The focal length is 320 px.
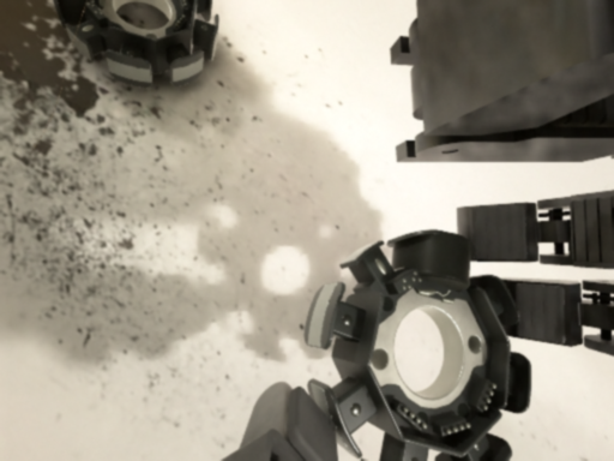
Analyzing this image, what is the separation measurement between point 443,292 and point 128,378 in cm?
14.3

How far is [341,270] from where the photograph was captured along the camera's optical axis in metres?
0.20

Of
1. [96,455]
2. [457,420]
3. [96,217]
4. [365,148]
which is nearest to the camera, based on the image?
[457,420]

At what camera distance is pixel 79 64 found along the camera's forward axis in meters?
0.18

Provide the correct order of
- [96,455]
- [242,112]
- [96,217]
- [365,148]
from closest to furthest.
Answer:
[96,455] < [96,217] < [242,112] < [365,148]

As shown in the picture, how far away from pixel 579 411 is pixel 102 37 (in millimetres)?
379

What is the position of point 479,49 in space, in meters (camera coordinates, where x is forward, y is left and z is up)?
(0.042, -0.022, 0.024)

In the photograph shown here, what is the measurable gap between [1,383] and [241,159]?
15.2 centimetres

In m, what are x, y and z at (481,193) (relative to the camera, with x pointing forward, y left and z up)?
(0.254, -0.138, 0.029)

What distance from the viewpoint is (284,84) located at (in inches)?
8.82

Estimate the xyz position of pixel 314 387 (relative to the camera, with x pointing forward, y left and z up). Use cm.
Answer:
(10.1, -0.2, -4.9)

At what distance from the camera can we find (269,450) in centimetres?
6.9

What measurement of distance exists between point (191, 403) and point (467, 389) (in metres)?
0.12

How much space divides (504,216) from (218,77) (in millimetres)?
184

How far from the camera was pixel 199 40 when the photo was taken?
197mm

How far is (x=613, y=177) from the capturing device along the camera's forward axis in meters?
0.32

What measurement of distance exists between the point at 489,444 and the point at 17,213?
223 mm

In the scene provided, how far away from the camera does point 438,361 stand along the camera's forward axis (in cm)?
19.9

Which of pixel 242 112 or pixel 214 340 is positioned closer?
pixel 214 340

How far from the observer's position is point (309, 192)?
0.20 metres

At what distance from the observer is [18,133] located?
16.2cm

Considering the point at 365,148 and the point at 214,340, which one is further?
the point at 365,148
